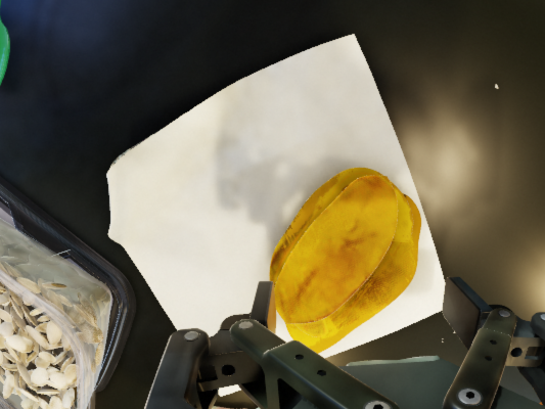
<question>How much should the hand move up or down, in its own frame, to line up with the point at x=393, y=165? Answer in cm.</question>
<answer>up by 6.1 cm</answer>
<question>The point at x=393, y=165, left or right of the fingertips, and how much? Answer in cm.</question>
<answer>right by 1.8 cm</answer>
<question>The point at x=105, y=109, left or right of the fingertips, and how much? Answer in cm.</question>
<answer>left by 13.9 cm</answer>
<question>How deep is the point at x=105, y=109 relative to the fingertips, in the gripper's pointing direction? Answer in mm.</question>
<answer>16 mm</answer>
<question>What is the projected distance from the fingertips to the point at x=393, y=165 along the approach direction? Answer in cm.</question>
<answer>1.6 cm</answer>
